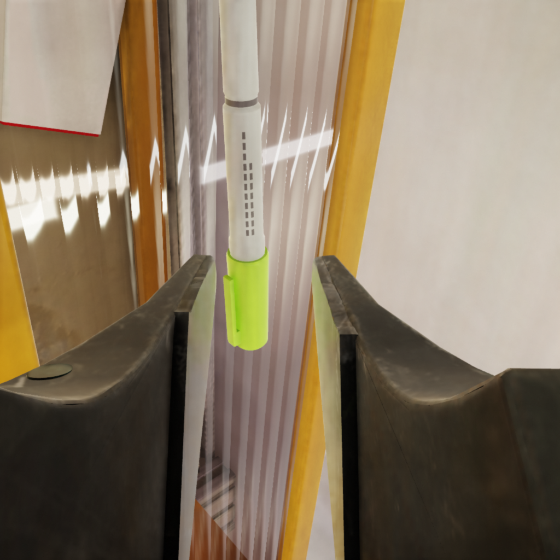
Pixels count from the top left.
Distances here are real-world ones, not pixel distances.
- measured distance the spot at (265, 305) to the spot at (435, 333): 14.7 cm
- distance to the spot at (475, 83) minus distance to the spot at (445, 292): -5.1 cm
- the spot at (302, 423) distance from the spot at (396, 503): 20.8 cm
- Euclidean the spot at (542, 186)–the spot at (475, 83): 5.0 cm
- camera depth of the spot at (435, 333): 30.9 cm
